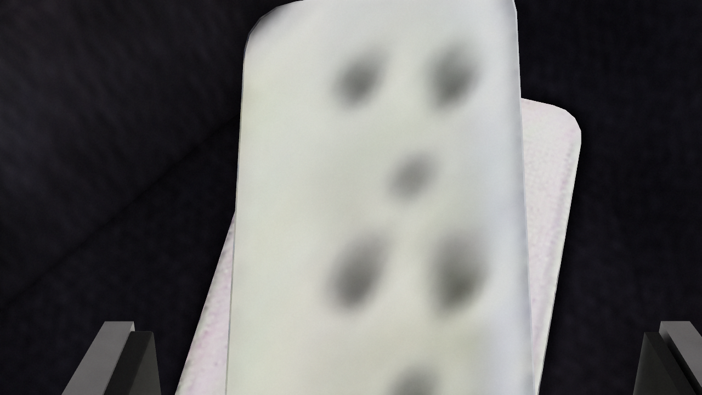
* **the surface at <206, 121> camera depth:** 0.205m
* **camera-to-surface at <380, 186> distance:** 0.137m
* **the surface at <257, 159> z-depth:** 0.139m
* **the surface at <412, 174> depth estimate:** 0.138m
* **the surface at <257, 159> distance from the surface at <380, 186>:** 0.022m
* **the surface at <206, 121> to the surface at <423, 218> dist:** 0.088m
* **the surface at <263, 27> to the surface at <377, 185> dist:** 0.037m
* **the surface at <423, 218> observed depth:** 0.135m
